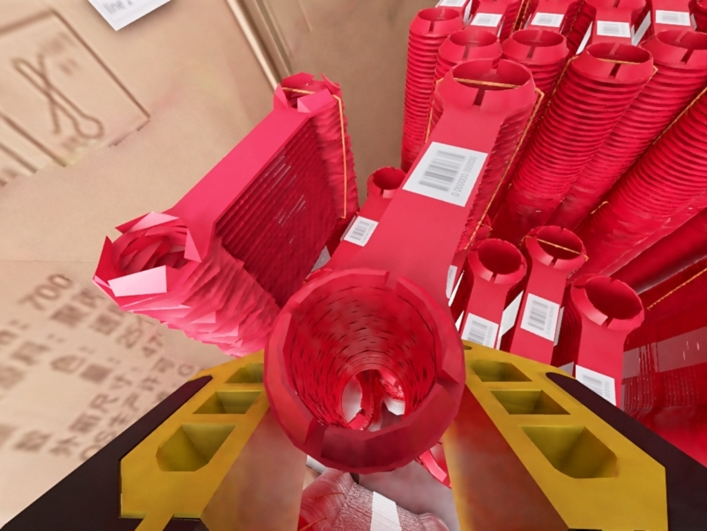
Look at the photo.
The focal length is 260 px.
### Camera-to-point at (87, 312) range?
0.181 m

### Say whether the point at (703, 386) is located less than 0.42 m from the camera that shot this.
yes

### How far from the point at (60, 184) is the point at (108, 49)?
0.089 m

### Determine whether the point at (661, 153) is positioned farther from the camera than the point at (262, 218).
yes

